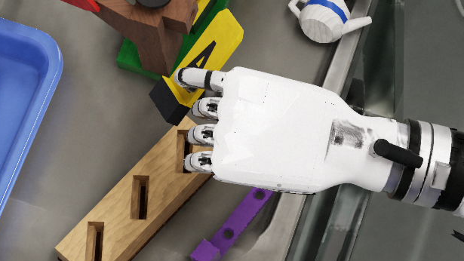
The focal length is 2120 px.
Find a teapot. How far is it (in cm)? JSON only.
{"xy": [316, 26], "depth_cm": 175.2}
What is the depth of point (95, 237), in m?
1.729
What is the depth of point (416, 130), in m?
1.487
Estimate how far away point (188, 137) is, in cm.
151.5
